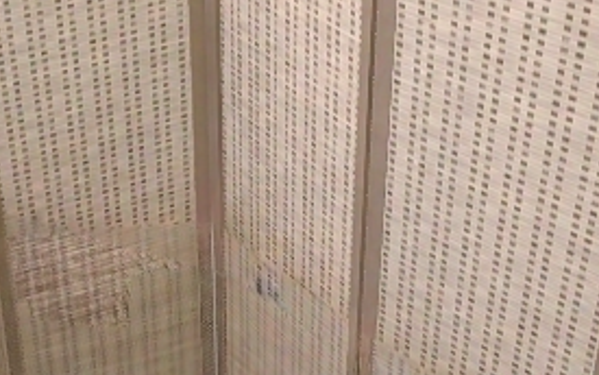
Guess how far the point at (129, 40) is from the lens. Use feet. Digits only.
7.4
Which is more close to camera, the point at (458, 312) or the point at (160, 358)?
point at (458, 312)
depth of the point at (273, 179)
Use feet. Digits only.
7.6
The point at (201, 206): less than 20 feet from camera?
yes
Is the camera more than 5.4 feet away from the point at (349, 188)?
yes
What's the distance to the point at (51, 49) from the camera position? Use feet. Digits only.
7.2
